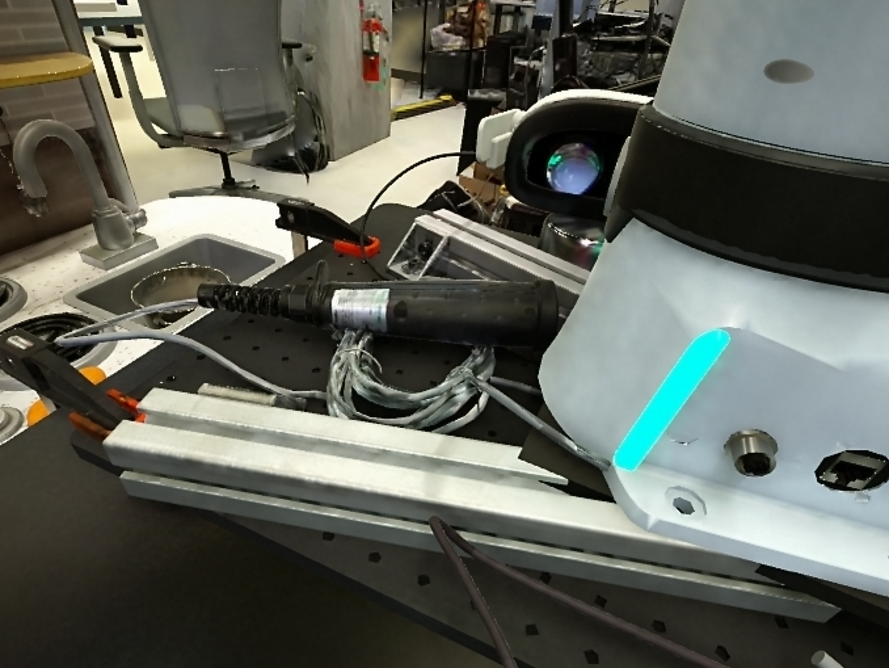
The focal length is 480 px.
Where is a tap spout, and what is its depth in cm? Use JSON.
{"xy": [21, 154], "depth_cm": 56.6}
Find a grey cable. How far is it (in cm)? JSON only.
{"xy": [441, 406], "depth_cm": 27.8}
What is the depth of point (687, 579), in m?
0.21
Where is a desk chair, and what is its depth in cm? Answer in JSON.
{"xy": [227, 78], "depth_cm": 160.1}
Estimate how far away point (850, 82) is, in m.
0.13
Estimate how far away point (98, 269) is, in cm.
69.7
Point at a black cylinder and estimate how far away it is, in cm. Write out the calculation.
Pixel: (493, 309)
Edges: (198, 288), (558, 317)
Apparent size = √((558 - 198)² + (317 - 288)²) = 361 px
Real size ≈ 24.8 cm
Depth = focal length · real size / apparent size = 480 · 24.8 / 361 = 33.0 cm
